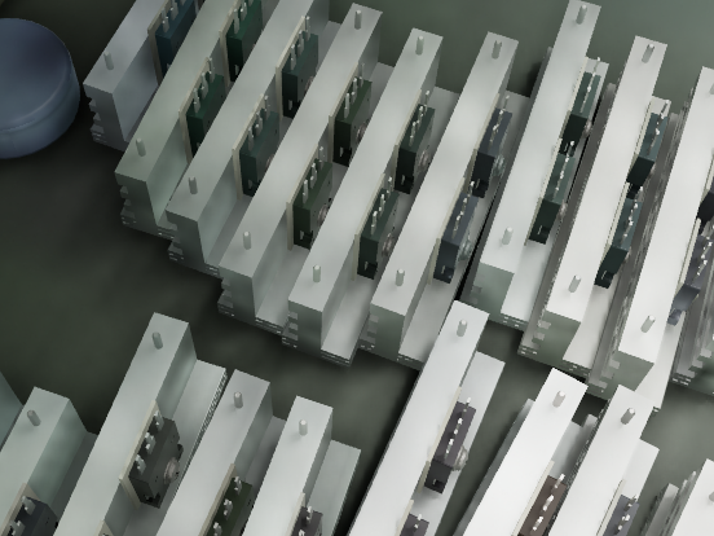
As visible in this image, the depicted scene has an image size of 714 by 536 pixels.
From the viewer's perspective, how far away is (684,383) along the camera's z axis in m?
0.28

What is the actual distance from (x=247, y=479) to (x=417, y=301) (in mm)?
63

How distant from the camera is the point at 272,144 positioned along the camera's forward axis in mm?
290

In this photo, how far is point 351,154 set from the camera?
300 mm

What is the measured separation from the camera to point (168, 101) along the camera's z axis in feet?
0.94

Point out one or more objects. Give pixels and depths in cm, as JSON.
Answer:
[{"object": "blue-grey cap", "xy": [31, 71], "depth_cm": 30.2}]

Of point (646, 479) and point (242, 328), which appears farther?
point (242, 328)

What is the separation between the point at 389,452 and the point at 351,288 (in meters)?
0.06

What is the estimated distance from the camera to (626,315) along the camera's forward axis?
0.864 ft

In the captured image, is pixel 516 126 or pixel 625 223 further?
pixel 516 126

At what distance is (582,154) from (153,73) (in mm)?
129

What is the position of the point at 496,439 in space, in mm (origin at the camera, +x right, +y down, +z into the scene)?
(36, 44, 273)

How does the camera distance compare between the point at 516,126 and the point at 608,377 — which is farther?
the point at 516,126

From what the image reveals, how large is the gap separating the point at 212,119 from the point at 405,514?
4.91 inches

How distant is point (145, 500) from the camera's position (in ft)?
0.82

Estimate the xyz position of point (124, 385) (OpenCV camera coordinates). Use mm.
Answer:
(-54, 27, 245)

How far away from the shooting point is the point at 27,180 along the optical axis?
0.30m

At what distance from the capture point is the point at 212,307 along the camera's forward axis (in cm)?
28.8
